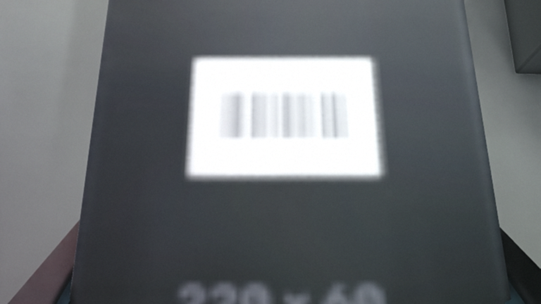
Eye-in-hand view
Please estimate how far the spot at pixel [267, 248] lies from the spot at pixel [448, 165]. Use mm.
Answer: about 36 mm
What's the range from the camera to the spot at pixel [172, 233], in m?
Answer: about 0.087 m
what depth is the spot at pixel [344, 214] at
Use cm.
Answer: about 8.8 cm
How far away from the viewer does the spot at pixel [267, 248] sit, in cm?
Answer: about 8.6 cm
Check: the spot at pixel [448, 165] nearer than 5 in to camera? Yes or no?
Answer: yes
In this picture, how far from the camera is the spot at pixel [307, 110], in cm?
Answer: about 9.5 cm
